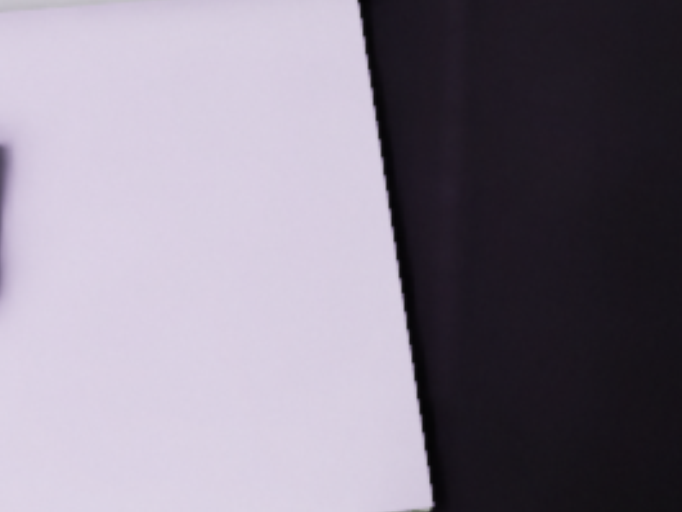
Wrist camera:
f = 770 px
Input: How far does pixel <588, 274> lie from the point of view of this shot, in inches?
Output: 8.3 inches.
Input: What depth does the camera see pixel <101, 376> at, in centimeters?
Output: 19.5 centimeters.
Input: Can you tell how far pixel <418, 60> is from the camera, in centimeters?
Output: 25.0 centimeters.
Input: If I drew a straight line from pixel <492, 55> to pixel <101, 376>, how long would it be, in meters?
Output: 0.152 meters.
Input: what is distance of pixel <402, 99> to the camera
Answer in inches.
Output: 9.6 inches.
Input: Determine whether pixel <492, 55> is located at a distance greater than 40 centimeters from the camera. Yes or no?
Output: No.
